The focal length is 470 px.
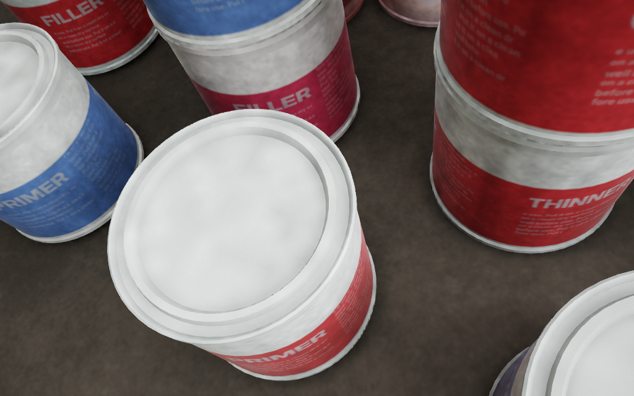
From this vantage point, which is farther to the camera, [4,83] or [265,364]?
[4,83]

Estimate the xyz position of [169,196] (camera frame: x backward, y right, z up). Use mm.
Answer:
(-214, -67, 1)

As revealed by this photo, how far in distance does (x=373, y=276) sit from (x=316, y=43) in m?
0.137

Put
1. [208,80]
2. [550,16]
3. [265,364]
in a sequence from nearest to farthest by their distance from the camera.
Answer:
1. [550,16]
2. [265,364]
3. [208,80]

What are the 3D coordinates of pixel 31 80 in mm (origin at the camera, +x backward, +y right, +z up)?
(-271, -165, 68)

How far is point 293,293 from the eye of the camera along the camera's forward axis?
0.178 m

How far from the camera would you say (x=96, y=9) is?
0.360m

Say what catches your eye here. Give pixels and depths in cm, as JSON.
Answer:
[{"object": "paint can", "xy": [293, 270], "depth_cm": 18.5}]

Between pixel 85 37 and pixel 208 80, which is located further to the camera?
pixel 85 37

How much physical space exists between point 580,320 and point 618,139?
0.224 ft

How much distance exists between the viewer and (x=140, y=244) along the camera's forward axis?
20.4 centimetres

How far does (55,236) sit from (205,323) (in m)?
0.201

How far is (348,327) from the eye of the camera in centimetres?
23.8

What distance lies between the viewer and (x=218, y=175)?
0.214 metres

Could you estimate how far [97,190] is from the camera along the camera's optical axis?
311 millimetres

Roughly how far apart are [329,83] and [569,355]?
7.73 inches

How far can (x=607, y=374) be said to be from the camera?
0.149m

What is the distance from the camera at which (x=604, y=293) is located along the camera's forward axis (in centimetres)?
15.9
